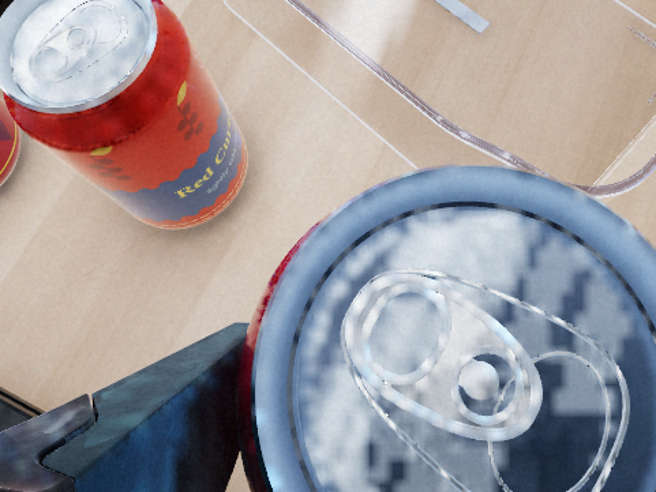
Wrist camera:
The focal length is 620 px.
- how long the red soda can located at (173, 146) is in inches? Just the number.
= 4.7
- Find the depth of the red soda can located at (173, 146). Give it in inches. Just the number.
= 8.8
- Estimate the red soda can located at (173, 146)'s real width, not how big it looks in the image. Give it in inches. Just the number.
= 2.5
